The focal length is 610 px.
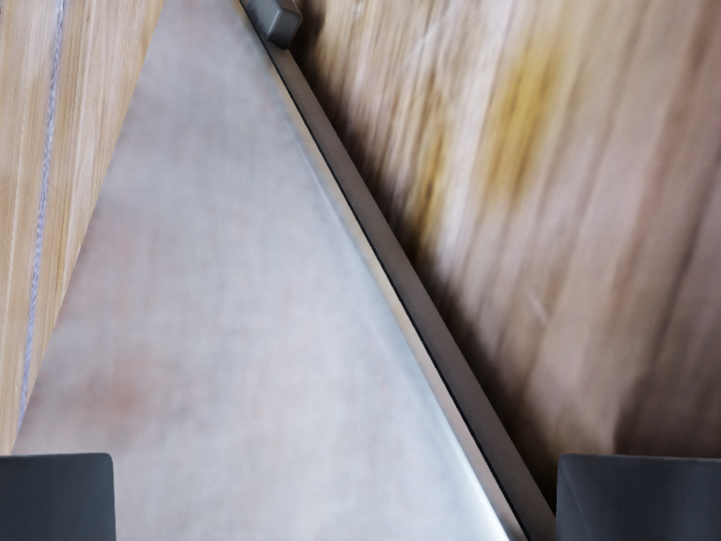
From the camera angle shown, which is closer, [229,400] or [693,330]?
[693,330]

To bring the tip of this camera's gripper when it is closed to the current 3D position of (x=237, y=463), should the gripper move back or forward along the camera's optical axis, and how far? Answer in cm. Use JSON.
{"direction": "forward", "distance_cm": 5.2}

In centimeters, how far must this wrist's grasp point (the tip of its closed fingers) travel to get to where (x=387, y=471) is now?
1.6

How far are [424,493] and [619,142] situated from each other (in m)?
0.059

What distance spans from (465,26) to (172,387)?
4.54 inches

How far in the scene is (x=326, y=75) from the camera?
148mm

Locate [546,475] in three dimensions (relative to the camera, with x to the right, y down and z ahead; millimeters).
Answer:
(30, 33, 96)

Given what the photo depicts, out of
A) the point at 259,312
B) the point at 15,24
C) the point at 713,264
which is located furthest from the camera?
the point at 15,24

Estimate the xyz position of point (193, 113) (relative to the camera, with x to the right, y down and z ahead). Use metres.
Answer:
(-0.044, -0.041, 0.159)

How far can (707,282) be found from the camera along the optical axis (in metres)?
0.079

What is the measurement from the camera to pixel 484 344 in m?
0.107

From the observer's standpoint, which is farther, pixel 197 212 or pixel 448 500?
pixel 197 212

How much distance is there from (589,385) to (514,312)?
0.056 ft

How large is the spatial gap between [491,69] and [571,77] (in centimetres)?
1.7

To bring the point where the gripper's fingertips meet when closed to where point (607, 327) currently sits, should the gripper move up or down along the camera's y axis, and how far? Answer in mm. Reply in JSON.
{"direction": "up", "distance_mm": 23}

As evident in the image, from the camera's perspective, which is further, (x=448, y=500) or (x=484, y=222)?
(x=484, y=222)

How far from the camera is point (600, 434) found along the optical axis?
9.0 centimetres

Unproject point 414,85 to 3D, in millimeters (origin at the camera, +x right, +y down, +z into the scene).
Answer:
(11, -38, 124)

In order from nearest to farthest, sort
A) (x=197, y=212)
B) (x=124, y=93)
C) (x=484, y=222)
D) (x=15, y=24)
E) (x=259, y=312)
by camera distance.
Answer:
(x=484, y=222) < (x=259, y=312) < (x=197, y=212) < (x=124, y=93) < (x=15, y=24)

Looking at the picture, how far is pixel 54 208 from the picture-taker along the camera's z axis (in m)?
0.370

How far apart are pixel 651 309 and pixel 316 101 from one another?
0.293 ft

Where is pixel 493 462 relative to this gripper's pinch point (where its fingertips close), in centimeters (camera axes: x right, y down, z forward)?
(2.3, -0.4, 0.7)

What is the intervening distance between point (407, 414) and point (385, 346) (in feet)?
0.038

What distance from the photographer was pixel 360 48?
0.138 metres

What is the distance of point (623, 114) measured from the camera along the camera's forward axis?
8.9cm

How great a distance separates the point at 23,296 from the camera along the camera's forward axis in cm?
43.8

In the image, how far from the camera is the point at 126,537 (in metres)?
0.187
